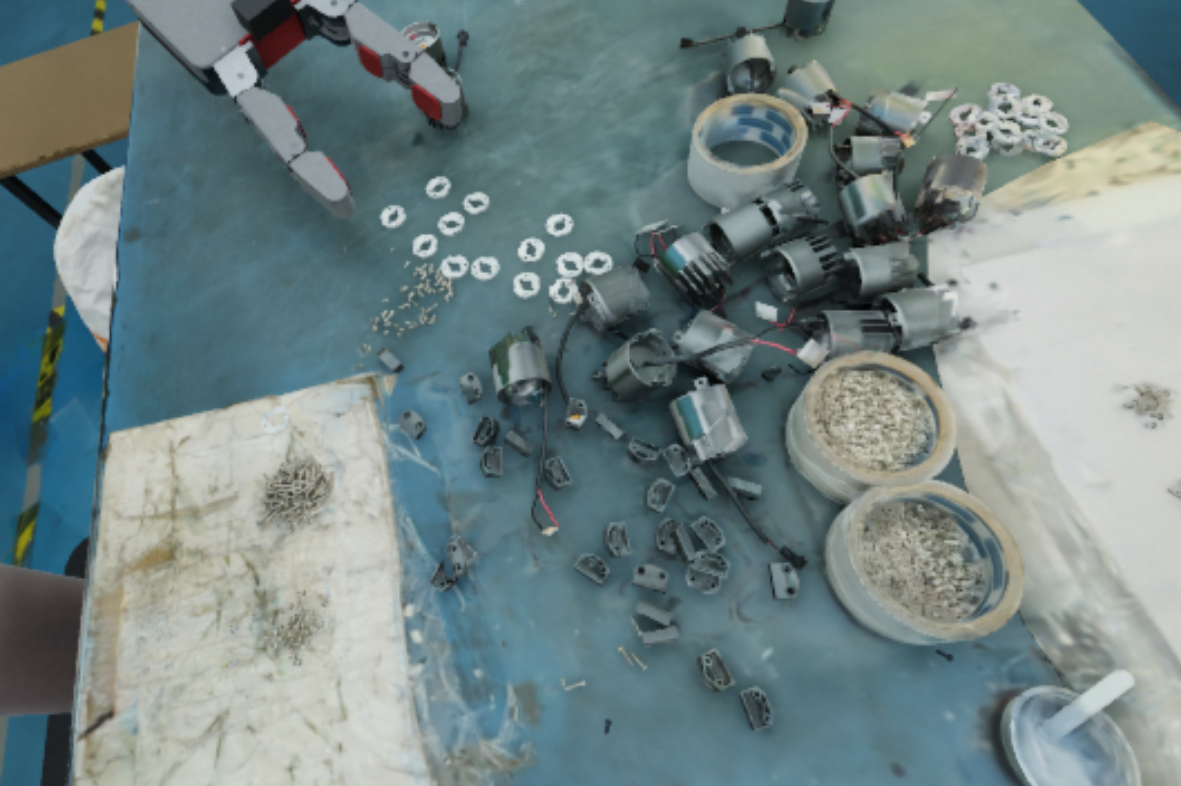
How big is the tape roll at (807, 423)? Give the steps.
True span ≈ 9.6 cm
Edges: (849, 353), (886, 488)
Span in pixels = sqrt((886 - 849)^2 + (488 - 353)^2) = 140 px
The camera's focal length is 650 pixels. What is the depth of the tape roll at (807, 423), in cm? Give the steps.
Distance from the camera = focal length * true span / span in pixels = 650 * 9.6 / 140 = 44.6 cm
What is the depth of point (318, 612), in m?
0.488
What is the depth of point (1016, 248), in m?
0.520
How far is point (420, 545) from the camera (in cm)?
50.0
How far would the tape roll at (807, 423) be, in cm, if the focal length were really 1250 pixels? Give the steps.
Distance from the camera = focal length * true span / span in pixels = 1250 * 9.6 / 140 = 85.7 cm
